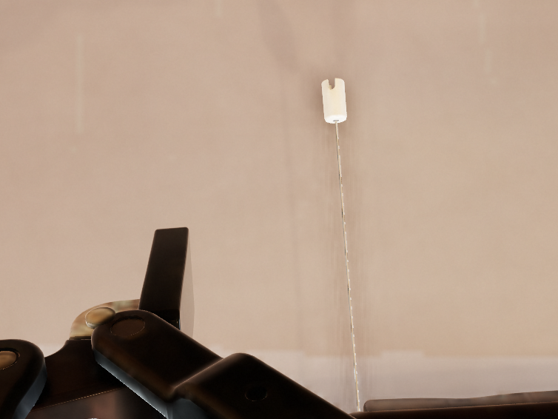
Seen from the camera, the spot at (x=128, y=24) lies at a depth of 43.2 cm.
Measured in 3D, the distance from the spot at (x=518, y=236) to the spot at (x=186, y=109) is 20.3 cm.
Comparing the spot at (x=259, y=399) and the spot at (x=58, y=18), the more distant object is the spot at (x=58, y=18).
